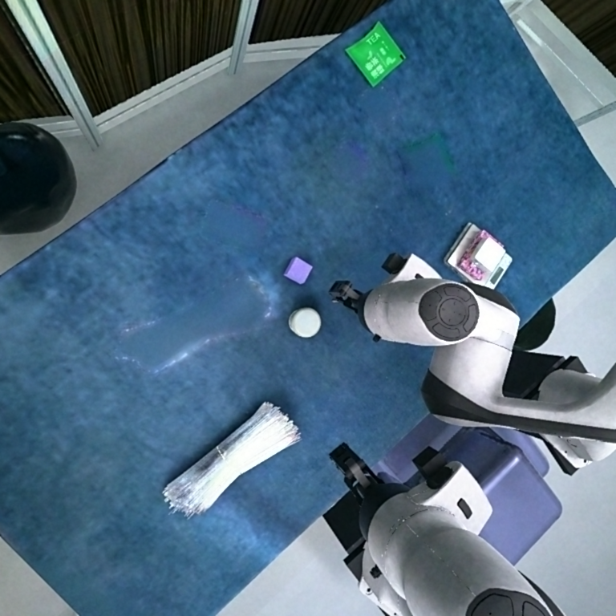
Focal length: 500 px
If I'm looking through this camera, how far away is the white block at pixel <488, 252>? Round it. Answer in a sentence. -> I'd say 101 cm.
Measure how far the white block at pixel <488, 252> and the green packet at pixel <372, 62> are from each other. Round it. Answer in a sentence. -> It's about 45 cm.
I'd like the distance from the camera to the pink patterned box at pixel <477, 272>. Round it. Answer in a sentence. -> The camera is 103 cm from the pink patterned box at pixel <477, 272>.
